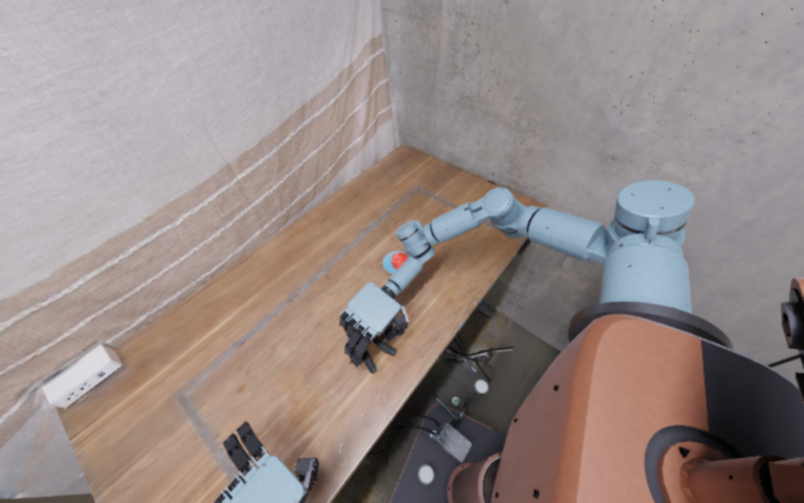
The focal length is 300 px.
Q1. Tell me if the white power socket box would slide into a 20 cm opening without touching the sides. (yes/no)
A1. yes

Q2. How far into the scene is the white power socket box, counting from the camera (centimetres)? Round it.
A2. 77

